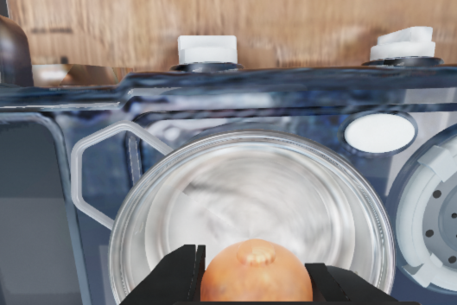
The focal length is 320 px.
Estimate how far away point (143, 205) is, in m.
0.11
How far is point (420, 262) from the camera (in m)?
0.15
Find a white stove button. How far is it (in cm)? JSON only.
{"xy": [358, 130], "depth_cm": 14.0}
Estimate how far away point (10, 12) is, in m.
0.17
